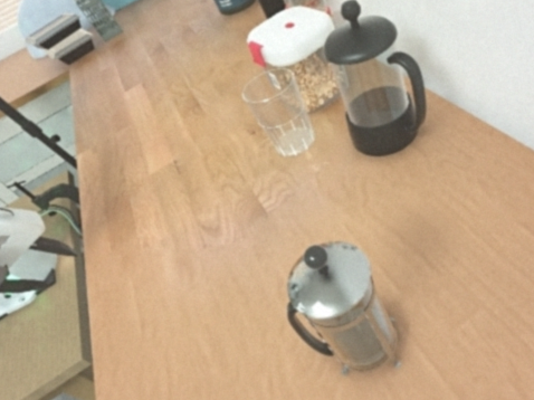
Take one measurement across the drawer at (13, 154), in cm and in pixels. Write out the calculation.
Actual span: about 12.7 cm
Edges: (5, 140), (23, 172)
Apparent span = sqrt((23 - 5)^2 + (172 - 140)^2) = 37 px
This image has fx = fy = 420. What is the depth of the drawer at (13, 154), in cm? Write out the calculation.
Distance from the camera = focal length * actual span / apparent span = 420 * 12.7 / 37 = 144.2 cm
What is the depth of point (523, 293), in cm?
44.2
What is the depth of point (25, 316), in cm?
89.2
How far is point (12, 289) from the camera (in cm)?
70.4
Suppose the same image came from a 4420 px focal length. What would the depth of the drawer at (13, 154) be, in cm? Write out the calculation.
Distance from the camera = focal length * actual span / apparent span = 4420 * 12.7 / 37 = 1517.1 cm
